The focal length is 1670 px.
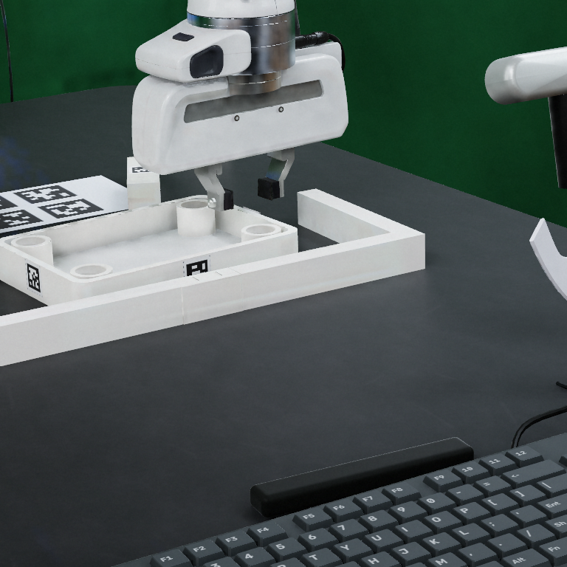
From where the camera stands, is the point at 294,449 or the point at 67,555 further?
the point at 294,449

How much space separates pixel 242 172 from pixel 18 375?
1.805 ft

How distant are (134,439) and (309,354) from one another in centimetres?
17.9

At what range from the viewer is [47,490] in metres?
0.987

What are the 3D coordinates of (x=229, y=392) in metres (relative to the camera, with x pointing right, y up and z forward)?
(-0.036, -0.073, 1.121)

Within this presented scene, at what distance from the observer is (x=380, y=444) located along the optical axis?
1034 mm

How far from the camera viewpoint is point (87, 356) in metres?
1.193

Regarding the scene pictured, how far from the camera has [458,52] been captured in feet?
7.894

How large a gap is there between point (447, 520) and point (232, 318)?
1.324ft

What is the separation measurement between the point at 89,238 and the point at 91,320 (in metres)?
0.216

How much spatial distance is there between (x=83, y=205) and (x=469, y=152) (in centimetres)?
100.4

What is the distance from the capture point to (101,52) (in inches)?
97.90

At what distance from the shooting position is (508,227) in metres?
1.457

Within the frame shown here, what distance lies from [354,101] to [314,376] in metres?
1.373

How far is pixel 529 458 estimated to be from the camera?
957mm

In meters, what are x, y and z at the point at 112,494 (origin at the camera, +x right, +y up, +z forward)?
(-0.100, -0.124, 0.979)

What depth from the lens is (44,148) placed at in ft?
5.856

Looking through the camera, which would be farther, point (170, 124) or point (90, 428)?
point (170, 124)

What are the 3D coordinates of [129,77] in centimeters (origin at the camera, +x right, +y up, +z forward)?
(-23.3, 31.2, 252.3)

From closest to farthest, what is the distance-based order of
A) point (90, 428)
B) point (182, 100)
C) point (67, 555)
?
point (67, 555) < point (90, 428) < point (182, 100)

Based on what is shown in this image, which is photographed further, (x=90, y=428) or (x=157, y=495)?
(x=90, y=428)

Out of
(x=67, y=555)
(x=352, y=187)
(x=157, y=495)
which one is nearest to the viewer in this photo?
(x=67, y=555)

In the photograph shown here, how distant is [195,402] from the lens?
1106mm
